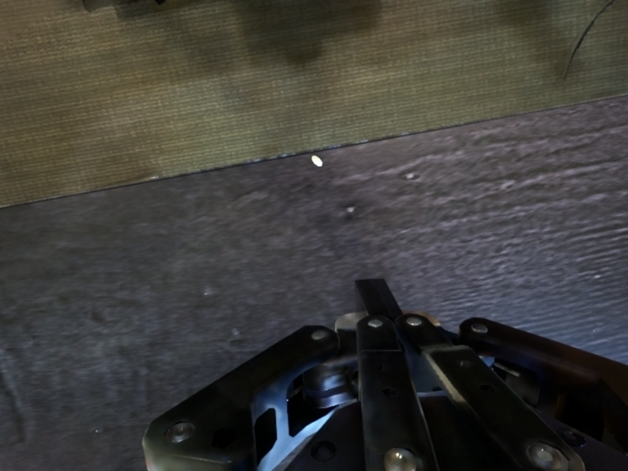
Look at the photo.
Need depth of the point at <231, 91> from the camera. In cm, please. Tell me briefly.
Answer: The point at <231, 91> is at a depth of 85.0cm.
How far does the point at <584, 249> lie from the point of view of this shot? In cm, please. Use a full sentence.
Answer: The estimated depth of the point at <584, 249> from the camera is 19.6cm.
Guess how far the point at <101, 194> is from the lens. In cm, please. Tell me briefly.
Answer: The depth of the point at <101, 194> is 18.0cm.
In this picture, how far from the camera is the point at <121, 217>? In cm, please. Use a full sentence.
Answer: The estimated depth of the point at <121, 217> from the camera is 18.3cm.
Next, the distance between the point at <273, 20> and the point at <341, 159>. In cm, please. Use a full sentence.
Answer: distance from the point at <273, 20> to the point at <341, 159> is roughly 76.4cm
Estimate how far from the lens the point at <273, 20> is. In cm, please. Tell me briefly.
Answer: The point at <273, 20> sits 81.7cm from the camera.
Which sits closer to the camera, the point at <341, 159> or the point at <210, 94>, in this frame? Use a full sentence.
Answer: Of the point at <341, 159> and the point at <210, 94>, the one in front from the camera's view is the point at <341, 159>.
